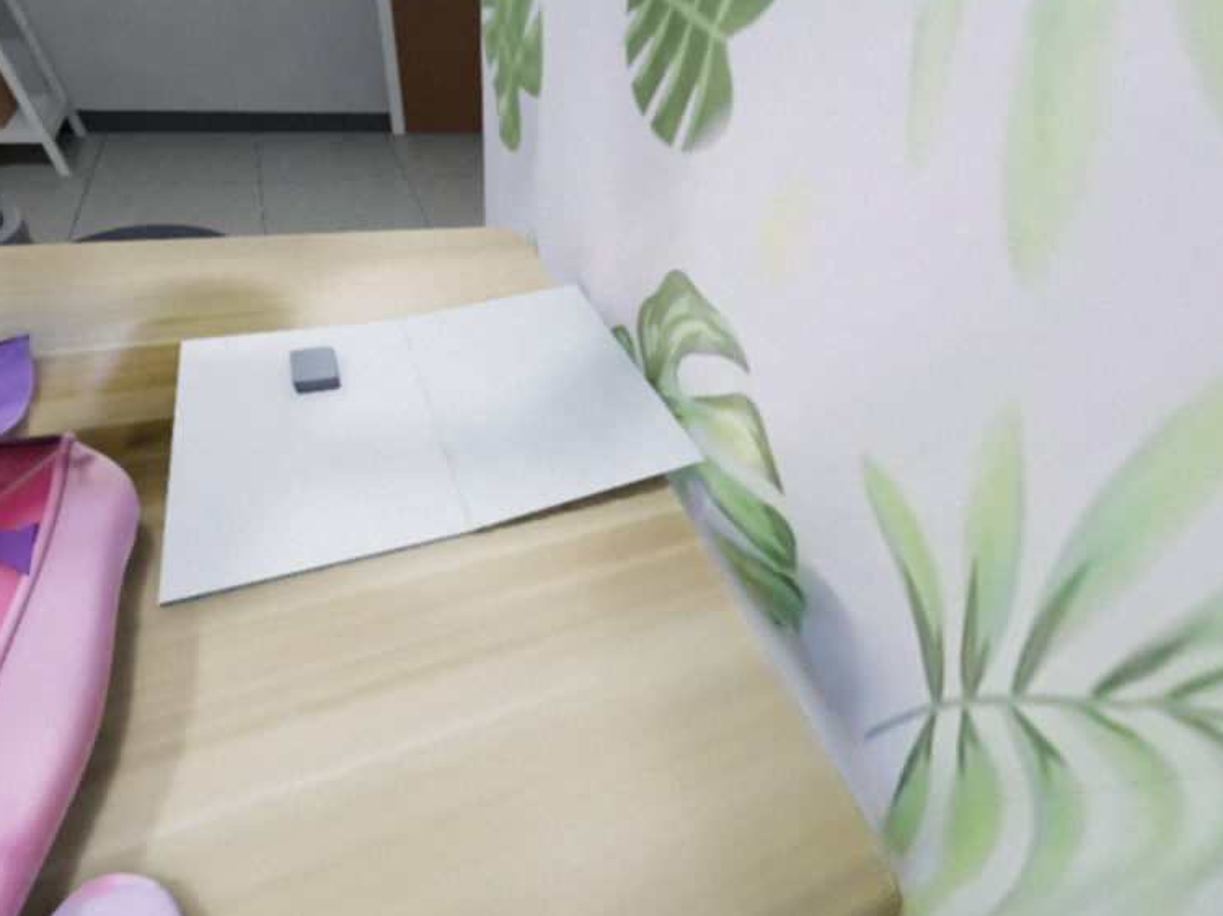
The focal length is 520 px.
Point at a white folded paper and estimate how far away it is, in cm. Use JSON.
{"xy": [374, 458], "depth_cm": 31.5}
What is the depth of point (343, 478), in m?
0.304
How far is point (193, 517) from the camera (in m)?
0.276
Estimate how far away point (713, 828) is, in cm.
21.5
